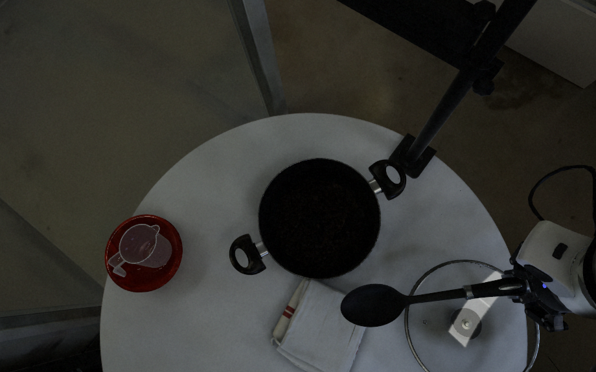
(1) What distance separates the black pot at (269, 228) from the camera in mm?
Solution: 813 millimetres.
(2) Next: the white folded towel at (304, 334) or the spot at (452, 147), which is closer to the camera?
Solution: The white folded towel at (304, 334).
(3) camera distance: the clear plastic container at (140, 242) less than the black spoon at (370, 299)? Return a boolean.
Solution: False
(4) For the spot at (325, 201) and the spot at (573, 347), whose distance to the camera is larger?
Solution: The spot at (573, 347).
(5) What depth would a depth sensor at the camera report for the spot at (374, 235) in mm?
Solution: 755 millimetres.
